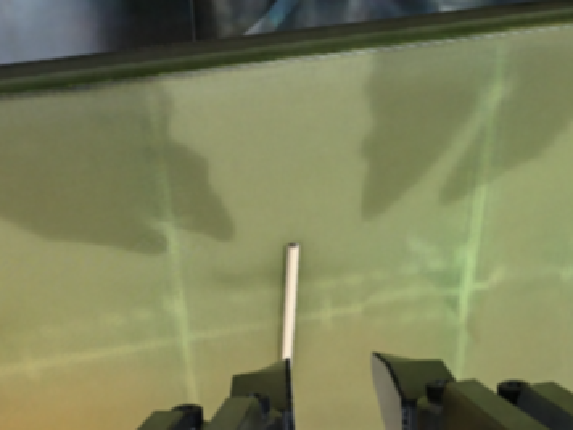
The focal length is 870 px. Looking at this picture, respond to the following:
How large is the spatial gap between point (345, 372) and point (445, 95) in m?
0.120

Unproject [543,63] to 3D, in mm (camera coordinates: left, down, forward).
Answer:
(-76, -45, 258)

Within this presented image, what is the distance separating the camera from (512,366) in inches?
13.70

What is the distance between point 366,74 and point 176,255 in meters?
0.082

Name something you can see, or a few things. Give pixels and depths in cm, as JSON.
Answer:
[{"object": "small stick", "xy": [293, 279], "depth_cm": 28.4}]

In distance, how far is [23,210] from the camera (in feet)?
0.815

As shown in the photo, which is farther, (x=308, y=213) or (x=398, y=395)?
(x=308, y=213)

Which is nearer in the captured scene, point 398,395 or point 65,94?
point 398,395

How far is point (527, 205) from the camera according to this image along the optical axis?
0.294 meters

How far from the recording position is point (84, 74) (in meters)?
0.232

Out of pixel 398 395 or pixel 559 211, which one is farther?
pixel 559 211

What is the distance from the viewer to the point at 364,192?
0.898ft

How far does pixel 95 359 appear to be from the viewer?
0.293 m

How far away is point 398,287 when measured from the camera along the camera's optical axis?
0.999ft

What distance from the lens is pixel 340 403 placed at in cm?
33.8

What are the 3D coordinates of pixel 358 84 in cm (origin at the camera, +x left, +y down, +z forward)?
(-2.0, -3.7, 24.8)

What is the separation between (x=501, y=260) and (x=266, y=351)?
0.089 metres

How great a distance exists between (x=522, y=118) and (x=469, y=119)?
0.018 meters
